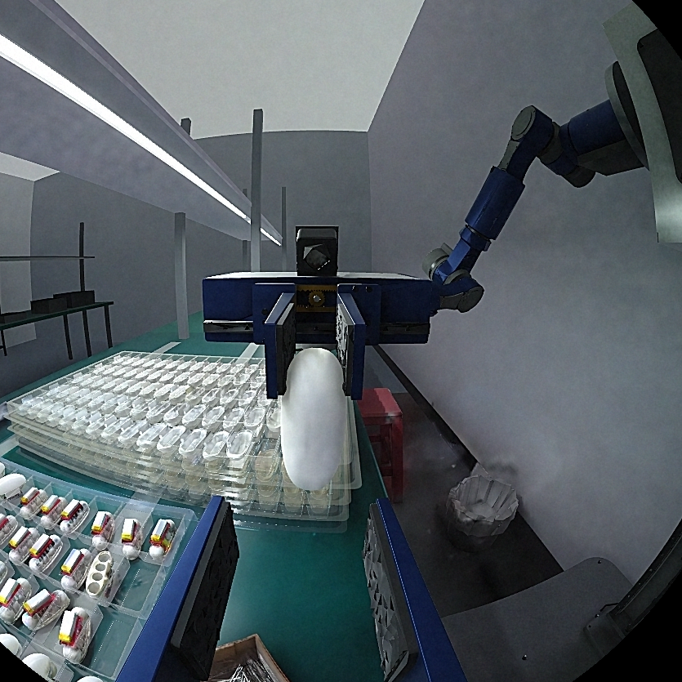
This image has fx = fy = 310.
1. Determine the vertical component, in the gripper camera image, of pixel (282, 608)'s offset from the gripper's pointing line. Report lengths in millimeters.
down by 202mm
2. Determine the vertical component, in the gripper camera image, of the lid near (307, 461)'s offset from the gripper's pointing line. Report lengths in millimeters.
up by 14mm
3. Determine the vertical component, in the gripper camera image, of pixel (206, 320)'s offset from the gripper's pointing line. Report lengths in millimeters.
up by 51mm
